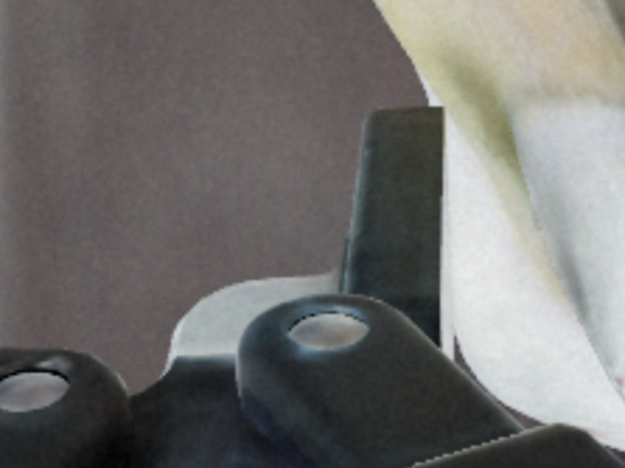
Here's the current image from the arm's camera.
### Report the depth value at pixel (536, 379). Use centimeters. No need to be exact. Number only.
20

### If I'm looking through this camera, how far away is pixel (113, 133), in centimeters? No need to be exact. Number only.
58

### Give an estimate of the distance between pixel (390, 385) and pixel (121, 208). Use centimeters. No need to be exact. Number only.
48

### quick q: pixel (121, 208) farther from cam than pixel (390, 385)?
yes

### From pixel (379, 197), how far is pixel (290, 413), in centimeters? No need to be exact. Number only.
3

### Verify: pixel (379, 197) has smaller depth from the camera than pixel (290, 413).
no

